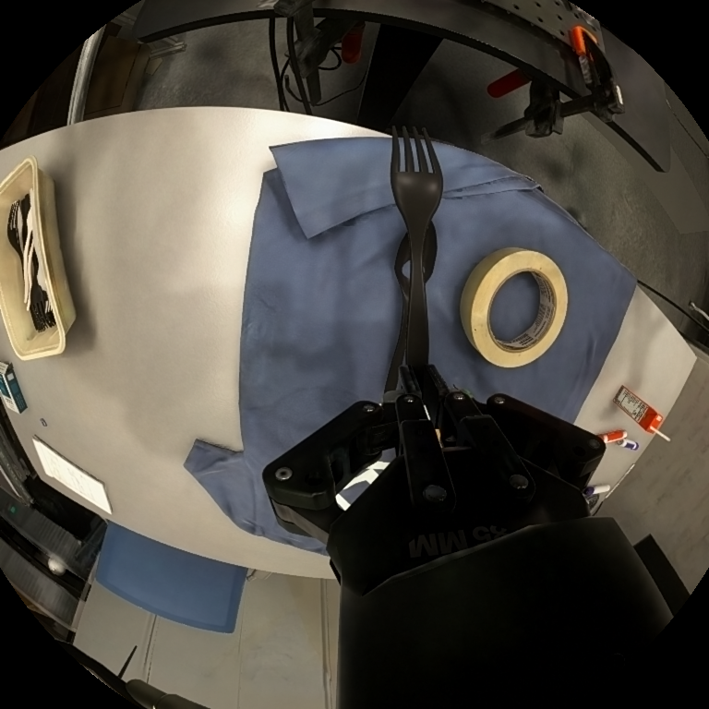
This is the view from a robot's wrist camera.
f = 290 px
Is the camera closer to the white rectangular paper @ (x=50, y=456) than to the black plastic fork @ (x=416, y=200)? Answer: No
I'm wondering how far the red small carton @ (x=631, y=402) is from the spot at (x=576, y=310). Answer: It's about 22.1 cm.
distance from camera to the red small carton @ (x=631, y=402)? Answer: Looks like 28.8 cm.
